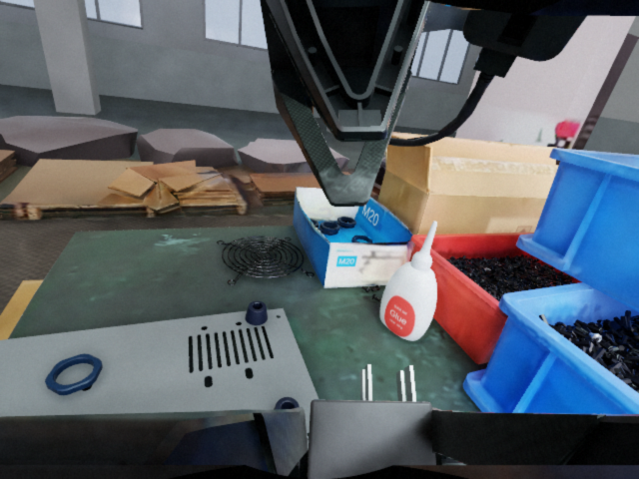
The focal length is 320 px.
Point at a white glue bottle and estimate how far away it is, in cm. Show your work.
Pixel: (410, 319)
Endpoints: (383, 292), (435, 310)
Apparent size = sqrt((435 - 383)^2 + (310 - 292)^2) = 55 px
Actual size ≈ 4.5 cm
Depth = focal length * actual size / apparent size = 320 * 4.5 / 55 = 26.2 cm
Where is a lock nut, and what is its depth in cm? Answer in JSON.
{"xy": [94, 375], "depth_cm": 19.6}
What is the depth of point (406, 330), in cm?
27.5
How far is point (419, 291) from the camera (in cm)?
25.9
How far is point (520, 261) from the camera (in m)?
0.380
